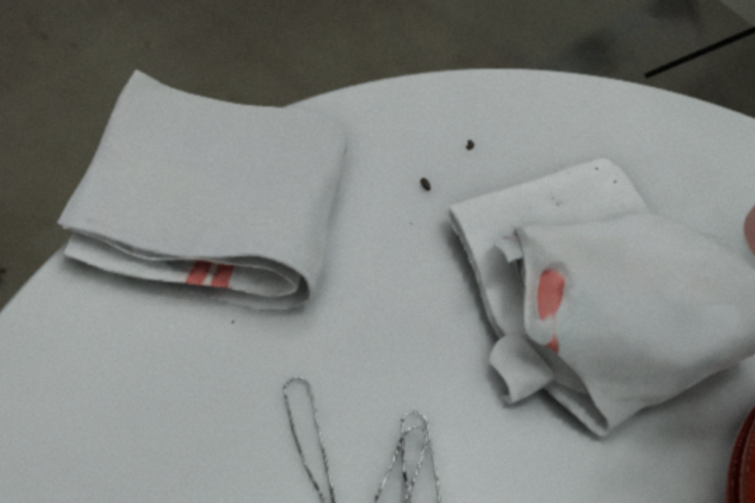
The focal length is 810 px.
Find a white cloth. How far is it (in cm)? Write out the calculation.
Location: (604, 279)
Endpoints: (494, 330), (737, 252)
Apparent span = √((737 − 494)² + (330 − 252)²) = 255 px
Actual span ≈ 17.1 cm
Depth = focal length × actual span / apparent span = 810 × 17.1 / 255 = 54.3 cm
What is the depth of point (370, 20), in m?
1.747
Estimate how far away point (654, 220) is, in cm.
57.4
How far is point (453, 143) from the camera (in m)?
0.630
